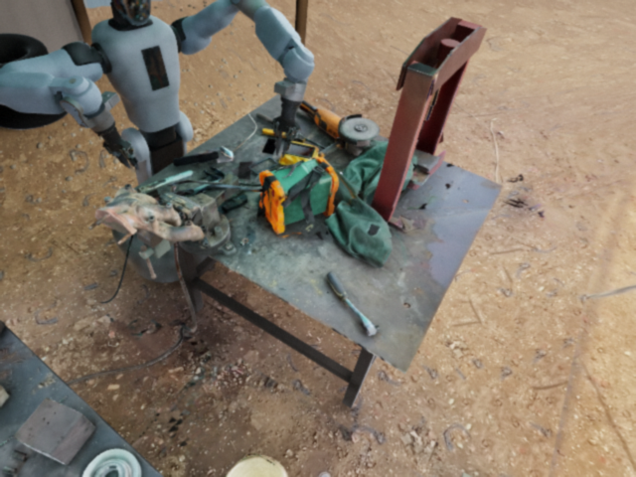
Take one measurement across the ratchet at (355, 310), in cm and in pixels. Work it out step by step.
True size ≈ 25.4 cm
Edge pixels: (326, 275), (375, 333)
Apparent size = √((375 − 326)² + (333 − 275)²) = 76 px
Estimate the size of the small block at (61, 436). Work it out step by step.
True size ≈ 13.6 cm
Edge pixels: (32, 414), (79, 450)
Apparent size = √((79 − 32)² + (450 − 414)²) = 59 px
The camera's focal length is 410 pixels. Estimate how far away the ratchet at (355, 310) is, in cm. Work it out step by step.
Distance = focal length × true size ÷ apparent size = 410 × 25.4 ÷ 76 = 137.0 cm
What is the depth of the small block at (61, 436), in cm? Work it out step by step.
Distance = focal length × true size ÷ apparent size = 410 × 13.6 ÷ 59 = 94.5 cm
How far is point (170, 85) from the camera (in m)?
1.560
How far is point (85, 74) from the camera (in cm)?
136.3
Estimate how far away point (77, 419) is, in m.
0.919
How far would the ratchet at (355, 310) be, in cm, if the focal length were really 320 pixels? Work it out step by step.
Distance = focal length × true size ÷ apparent size = 320 × 25.4 ÷ 76 = 106.9 cm
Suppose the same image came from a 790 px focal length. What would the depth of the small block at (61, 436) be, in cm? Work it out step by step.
Distance = focal length × true size ÷ apparent size = 790 × 13.6 ÷ 59 = 182.1 cm
